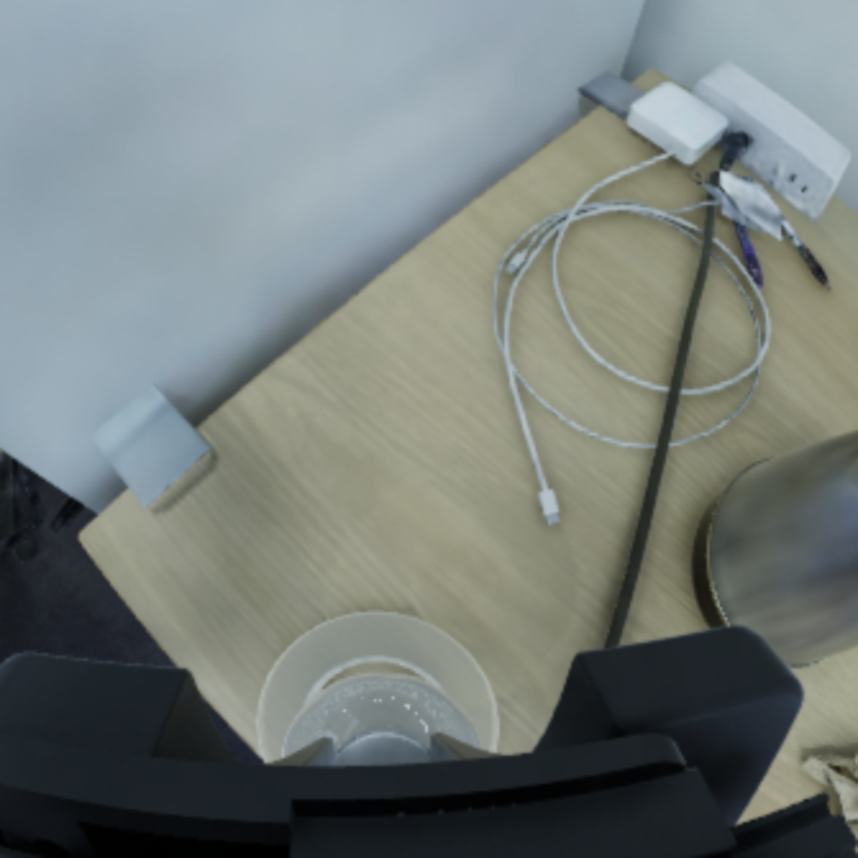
Operator: How far away along the pointing direction is the white charger cable seen at (549, 505) from the gripper fingertips? Report lengths in cm. Answer in JSON.
Robot: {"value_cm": 22}
Operator: Looking at the image, does the white charger cable seen at (549, 505) sit to the right of the end effector? Answer in JSON.
Robot: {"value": true}
Operator: I need to center on the black power cable seen at (628, 582). Shift left or right? Answer in JSON.
Robot: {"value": "right"}
Operator: Determine the axial distance between the fingertips and the black power cable seen at (628, 582). Report lengths in cm. Answer in JSON.
Robot: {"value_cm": 17}
